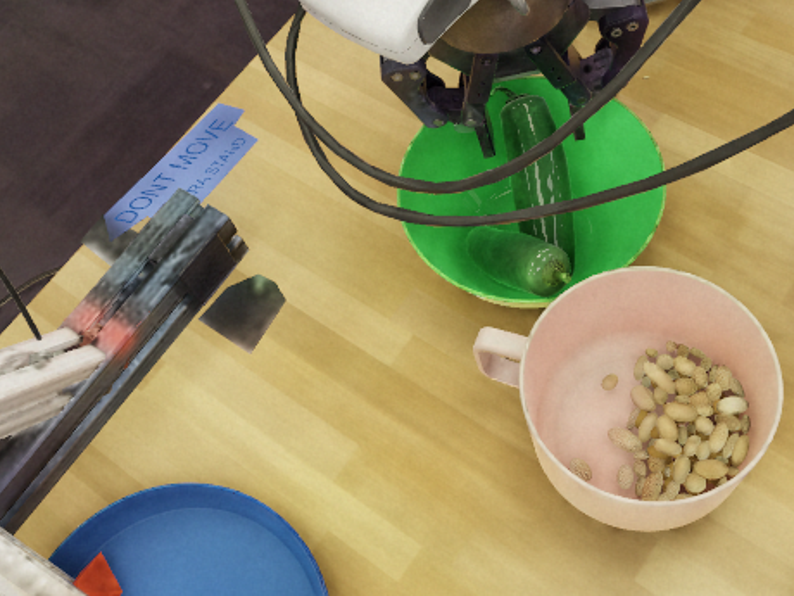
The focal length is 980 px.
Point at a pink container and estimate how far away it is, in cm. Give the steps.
Position in the image: (712, 320)
Endpoints: (578, 282), (720, 504)
Size in pixels = √((720 − 578)² + (504 − 282)²) = 264 px
True size ≈ 13.1 cm
Distance from the camera = focal length × true size / size in pixels = 980 × 13.1 / 264 = 48.6 cm
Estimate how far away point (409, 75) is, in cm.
51.3
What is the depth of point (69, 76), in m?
1.753
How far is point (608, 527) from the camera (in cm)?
54.1
